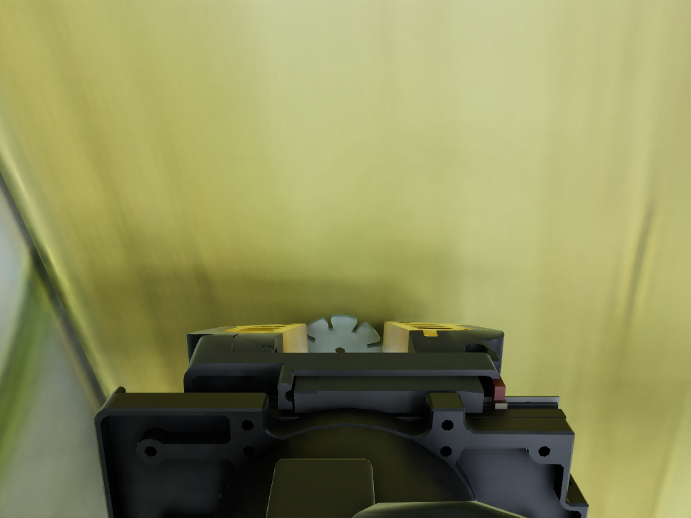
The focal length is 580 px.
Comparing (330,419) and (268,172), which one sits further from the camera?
(268,172)

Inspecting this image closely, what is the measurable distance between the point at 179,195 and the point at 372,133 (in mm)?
67

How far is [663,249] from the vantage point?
20.0 centimetres

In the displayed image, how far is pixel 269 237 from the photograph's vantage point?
199 mm

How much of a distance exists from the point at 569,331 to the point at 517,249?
44 mm

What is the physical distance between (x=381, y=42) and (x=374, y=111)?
20 millimetres

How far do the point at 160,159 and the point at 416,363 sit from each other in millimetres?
108

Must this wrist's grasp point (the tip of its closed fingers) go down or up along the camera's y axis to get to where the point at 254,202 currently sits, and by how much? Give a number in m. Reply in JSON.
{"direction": "up", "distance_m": 0.050}

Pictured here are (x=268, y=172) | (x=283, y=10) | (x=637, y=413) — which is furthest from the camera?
(x=637, y=413)

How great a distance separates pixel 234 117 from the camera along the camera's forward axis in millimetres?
177

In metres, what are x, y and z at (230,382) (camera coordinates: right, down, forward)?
(-0.027, 0.029, 0.134)

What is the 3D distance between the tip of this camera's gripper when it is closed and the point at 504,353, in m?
0.062

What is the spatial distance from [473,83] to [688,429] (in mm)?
182

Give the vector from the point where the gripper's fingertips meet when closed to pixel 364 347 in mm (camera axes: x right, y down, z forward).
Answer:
(7, 2, 1)

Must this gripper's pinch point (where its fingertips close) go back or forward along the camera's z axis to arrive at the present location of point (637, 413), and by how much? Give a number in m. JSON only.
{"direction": "forward", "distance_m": 0.023}

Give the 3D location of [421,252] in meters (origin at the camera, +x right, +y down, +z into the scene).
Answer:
(0.026, -0.002, 0.201)

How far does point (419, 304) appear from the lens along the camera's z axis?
21.3 cm

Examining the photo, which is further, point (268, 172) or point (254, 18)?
point (268, 172)

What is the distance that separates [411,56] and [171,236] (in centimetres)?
9.9

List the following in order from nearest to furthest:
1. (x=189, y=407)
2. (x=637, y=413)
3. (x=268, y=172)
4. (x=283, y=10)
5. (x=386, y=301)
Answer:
1. (x=189, y=407)
2. (x=283, y=10)
3. (x=268, y=172)
4. (x=386, y=301)
5. (x=637, y=413)

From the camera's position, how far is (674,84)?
0.560ft

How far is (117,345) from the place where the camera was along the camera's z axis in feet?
0.736

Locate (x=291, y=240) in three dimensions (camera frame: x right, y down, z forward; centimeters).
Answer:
(-1.9, -0.6, 19.9)

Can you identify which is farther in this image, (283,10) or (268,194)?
(268,194)

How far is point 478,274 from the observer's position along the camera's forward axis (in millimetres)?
206

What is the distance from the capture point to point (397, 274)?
206 mm

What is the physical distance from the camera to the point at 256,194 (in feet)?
0.624
